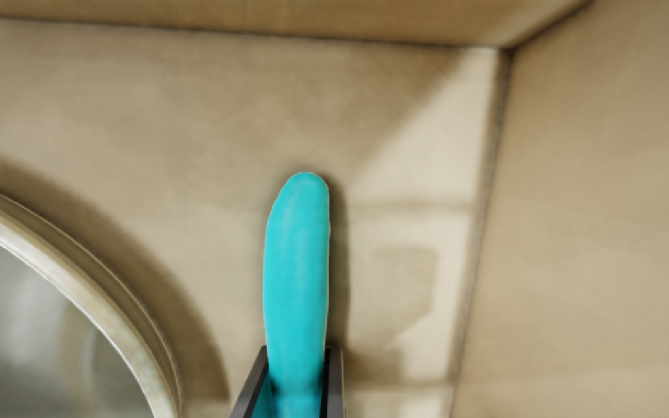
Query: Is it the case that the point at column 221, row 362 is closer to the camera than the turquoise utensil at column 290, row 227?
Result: No.
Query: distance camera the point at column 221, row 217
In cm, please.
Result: Roughly 6.3 cm.
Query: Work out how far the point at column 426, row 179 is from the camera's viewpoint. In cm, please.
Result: Around 6.6 cm.
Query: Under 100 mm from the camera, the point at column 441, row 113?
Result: Yes.
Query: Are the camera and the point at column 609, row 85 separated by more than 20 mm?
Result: Yes.
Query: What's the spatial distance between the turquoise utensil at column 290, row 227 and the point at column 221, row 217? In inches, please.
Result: I get 1.1 in.
